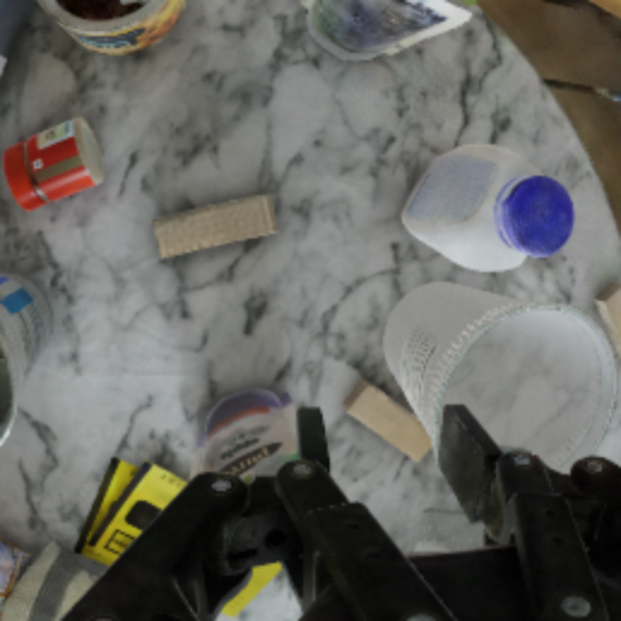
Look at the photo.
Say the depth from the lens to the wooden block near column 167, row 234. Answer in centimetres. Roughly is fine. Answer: ~33cm
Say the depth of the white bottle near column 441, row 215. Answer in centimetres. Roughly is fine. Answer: ~30cm
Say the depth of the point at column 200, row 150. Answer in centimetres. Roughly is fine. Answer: ~34cm
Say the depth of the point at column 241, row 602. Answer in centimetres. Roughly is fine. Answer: ~43cm
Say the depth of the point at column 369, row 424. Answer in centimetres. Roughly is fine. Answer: ~39cm
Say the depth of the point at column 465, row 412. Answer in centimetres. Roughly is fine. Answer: ~16cm
